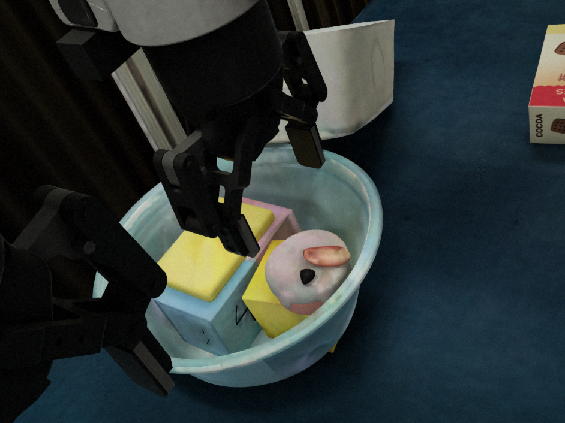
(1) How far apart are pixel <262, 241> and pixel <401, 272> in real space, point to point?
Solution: I'd say 134 mm.
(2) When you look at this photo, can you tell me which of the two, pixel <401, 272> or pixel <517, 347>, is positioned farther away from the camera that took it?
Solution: Looks like pixel <401, 272>.
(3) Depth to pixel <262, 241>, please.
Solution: It's 561 mm away.
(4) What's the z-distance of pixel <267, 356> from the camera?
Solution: Somewhere near 444 mm.
